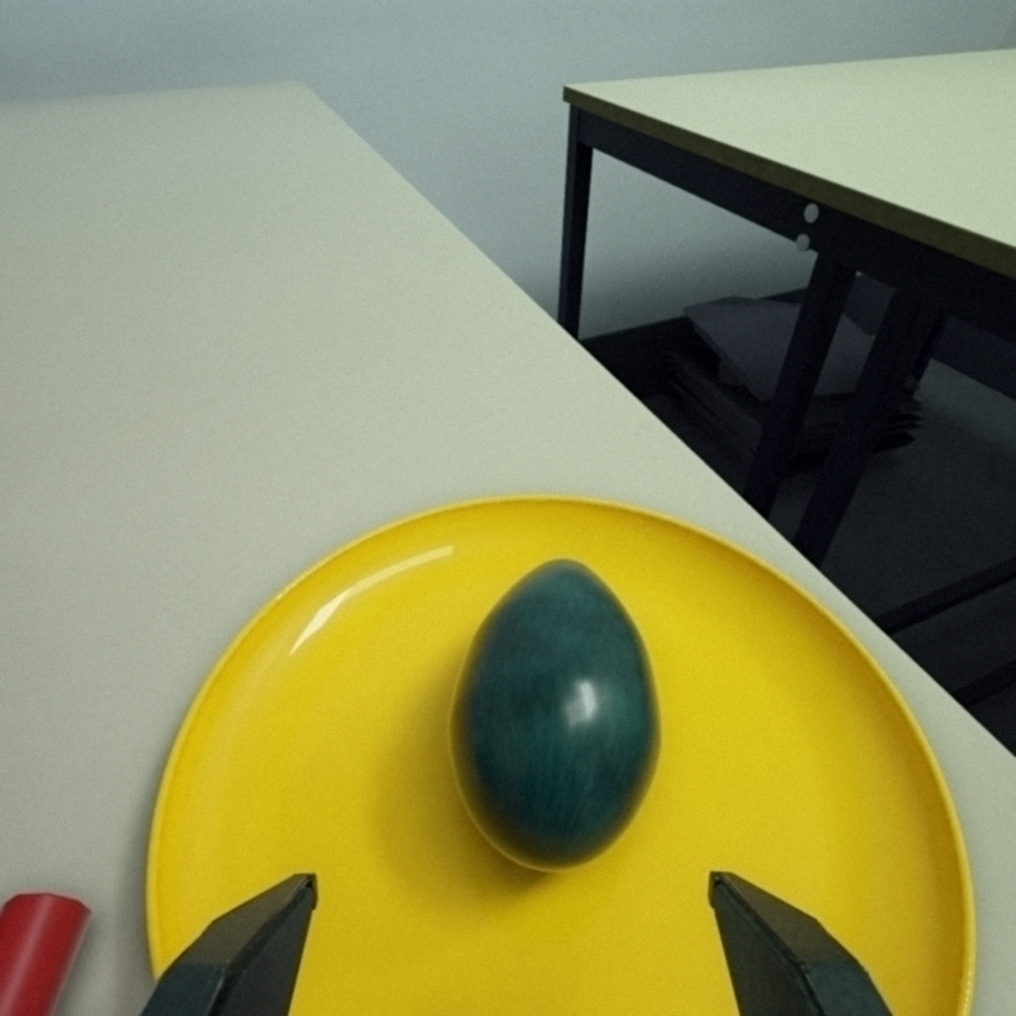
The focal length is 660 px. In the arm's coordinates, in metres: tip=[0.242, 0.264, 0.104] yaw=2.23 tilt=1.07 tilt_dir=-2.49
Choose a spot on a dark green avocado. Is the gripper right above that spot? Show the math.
Dark green avocado: at (539, 718)
Spot straight below the gripper: (510, 990)
Offset right in the picture ≈ 0.006 m
Offset up in the picture ≈ 0.037 m
Picture right, in the arm's axes = (cos(yaw), sin(yaw)) = (cos(2.23), sin(2.23)) = (-0.612, 0.790)
Picture up, in the arm's axes = (-sin(yaw), cos(yaw)) = (-0.790, -0.612)
Move = offset right × picture right + offset up × picture up = 0.006 × (-0.612, 0.790) + 0.037 × (-0.790, -0.612) = (-0.033, -0.018) m
Goal = tip + move = (0.242, 0.264) + (-0.033, -0.018) = (0.209, 0.246) m
Length of the move = √((-0.033)² + (-0.018)²) = 0.038 m
Lined up (within 0.02 m)? 0.038 ≥ 0.02, so no
